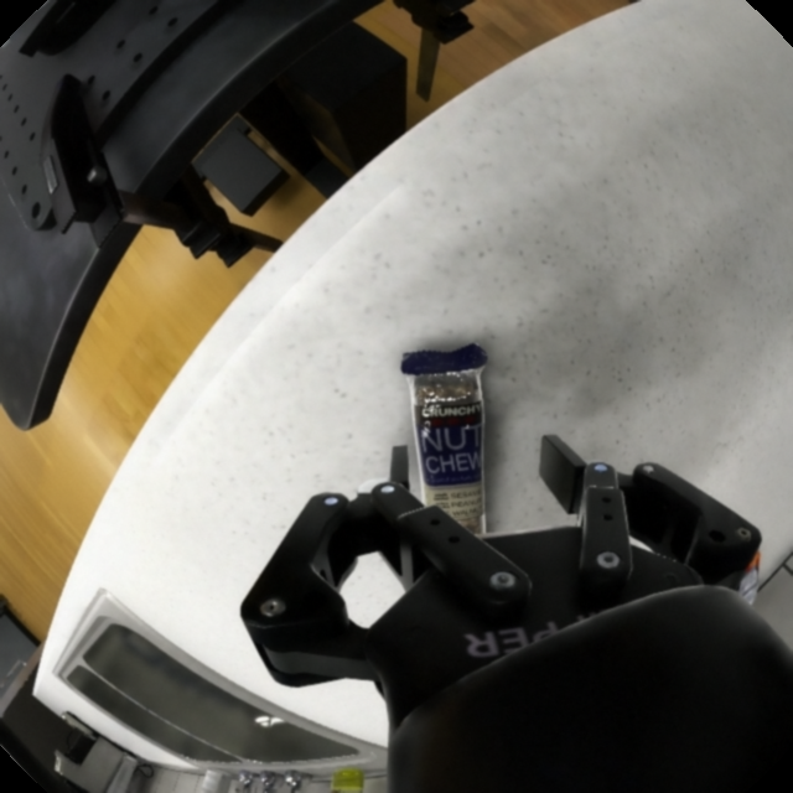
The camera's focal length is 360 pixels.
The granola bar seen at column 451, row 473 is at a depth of 18.1 cm.
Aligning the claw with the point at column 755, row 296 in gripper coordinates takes 22.0 cm to the right and 9.7 cm up.
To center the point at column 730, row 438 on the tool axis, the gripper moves 22.0 cm to the right and 1.1 cm down.
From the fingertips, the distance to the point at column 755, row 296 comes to 24.2 cm.
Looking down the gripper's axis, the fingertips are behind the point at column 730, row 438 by 2.7 cm.
